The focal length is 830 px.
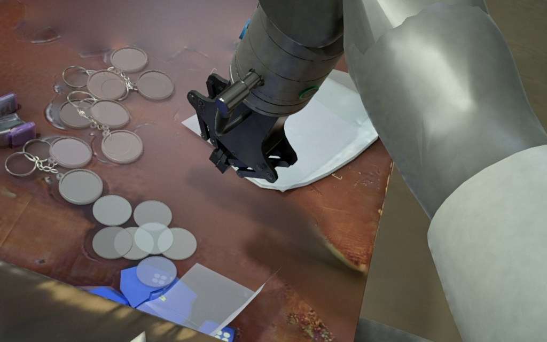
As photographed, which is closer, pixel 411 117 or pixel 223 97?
pixel 411 117

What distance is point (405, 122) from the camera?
343 millimetres

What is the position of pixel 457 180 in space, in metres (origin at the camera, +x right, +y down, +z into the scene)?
(0.070, 0.004, 0.317)

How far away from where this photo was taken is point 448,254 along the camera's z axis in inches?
11.80

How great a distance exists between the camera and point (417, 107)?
33.9 cm

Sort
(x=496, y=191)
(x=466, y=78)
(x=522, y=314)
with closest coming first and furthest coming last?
(x=522, y=314) < (x=496, y=191) < (x=466, y=78)

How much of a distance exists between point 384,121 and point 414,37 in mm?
37

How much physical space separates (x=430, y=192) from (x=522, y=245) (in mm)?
65

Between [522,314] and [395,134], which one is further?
[395,134]

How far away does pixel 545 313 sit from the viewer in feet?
0.838

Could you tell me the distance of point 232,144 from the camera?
60.4 cm

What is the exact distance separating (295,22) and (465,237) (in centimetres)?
17.2

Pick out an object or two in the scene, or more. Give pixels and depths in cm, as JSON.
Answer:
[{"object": "clear disc", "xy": [154, 234], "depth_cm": 78.5}, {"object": "keychain", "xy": [101, 110], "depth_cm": 87.3}]

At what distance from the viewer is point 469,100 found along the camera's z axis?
0.331 meters

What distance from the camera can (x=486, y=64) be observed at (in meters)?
0.339

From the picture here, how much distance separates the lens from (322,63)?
18.25 inches

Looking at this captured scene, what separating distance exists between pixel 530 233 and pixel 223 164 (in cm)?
39.2

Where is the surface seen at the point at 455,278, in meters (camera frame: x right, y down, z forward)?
(0.065, 0.038, 0.294)
